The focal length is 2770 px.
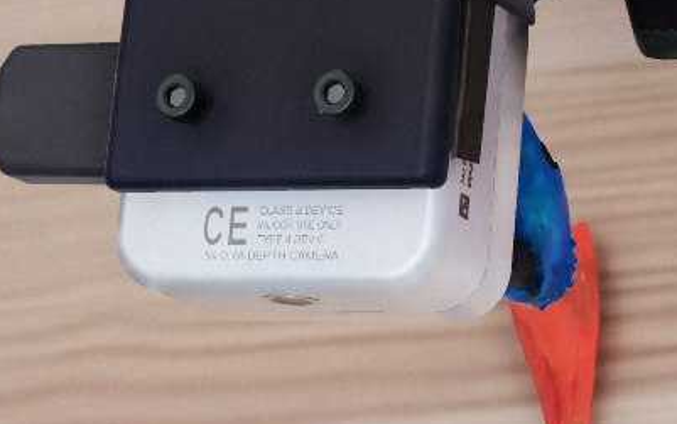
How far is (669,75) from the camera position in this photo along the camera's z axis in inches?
23.45

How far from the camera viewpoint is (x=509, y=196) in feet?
1.07

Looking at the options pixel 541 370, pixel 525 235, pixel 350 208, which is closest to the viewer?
pixel 350 208

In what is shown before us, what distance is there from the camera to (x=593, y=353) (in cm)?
55.7

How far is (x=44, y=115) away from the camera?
0.33 meters

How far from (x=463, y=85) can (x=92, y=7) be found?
33.7cm

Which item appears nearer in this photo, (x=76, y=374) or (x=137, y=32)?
(x=137, y=32)

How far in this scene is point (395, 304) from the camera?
0.32 metres

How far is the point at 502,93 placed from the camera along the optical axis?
32.4 cm

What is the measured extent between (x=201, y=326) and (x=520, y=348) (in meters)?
0.07

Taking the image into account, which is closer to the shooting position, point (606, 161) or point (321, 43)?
point (321, 43)

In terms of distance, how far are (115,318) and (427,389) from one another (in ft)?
0.24

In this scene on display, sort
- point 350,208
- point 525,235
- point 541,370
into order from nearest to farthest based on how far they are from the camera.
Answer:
1. point 350,208
2. point 525,235
3. point 541,370

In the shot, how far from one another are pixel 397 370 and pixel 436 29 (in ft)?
0.88

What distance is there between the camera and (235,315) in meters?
0.34

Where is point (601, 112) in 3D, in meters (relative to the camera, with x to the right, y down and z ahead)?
(0.057, -0.021, 0.594)

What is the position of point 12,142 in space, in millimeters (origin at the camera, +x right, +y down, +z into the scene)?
(-39, -8, 334)

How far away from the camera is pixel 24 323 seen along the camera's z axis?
0.60 meters

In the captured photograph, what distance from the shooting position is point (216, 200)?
0.32 metres

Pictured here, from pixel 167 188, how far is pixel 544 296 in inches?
5.08

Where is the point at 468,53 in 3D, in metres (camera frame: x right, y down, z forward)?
(0.015, -0.018, 0.313)

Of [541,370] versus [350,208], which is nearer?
[350,208]
